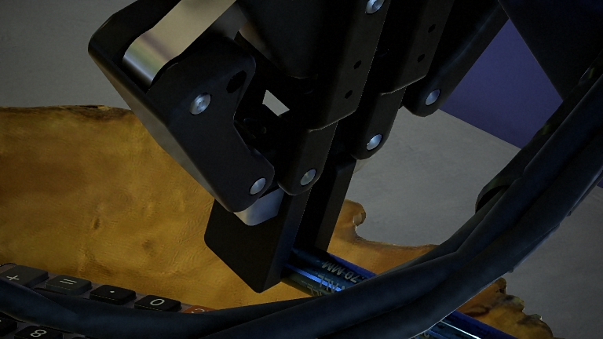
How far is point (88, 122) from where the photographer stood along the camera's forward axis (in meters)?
0.83

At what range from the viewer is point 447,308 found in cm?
33.1

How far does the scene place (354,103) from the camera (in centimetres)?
50.3

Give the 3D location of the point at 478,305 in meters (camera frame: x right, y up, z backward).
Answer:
(0.054, -0.042, -0.694)

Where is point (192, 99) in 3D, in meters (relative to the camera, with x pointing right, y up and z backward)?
(-0.022, 0.014, -0.460)

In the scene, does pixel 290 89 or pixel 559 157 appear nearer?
pixel 559 157

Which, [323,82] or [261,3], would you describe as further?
[323,82]

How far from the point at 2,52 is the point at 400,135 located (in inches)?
7.96

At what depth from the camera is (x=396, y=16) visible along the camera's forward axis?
1.659 feet

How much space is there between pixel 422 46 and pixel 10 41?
1.772 ft

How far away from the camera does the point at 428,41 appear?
1.672 ft

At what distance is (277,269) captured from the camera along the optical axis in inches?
21.61

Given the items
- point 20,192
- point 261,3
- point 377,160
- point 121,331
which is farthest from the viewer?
point 377,160

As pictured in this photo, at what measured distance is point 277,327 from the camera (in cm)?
31.9

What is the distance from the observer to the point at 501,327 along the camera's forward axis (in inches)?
26.99

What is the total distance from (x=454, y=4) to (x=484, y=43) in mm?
12

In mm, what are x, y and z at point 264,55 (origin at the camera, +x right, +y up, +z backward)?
(-8, 25, -495)

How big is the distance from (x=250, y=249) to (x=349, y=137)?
39mm

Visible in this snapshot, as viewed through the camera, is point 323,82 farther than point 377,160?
No

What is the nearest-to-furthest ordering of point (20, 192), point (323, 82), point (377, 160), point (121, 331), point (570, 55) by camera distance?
point (121, 331) < point (570, 55) < point (323, 82) < point (20, 192) < point (377, 160)

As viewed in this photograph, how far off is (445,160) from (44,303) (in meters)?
0.59

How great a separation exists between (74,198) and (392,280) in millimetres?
496

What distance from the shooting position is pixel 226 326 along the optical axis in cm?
32.3
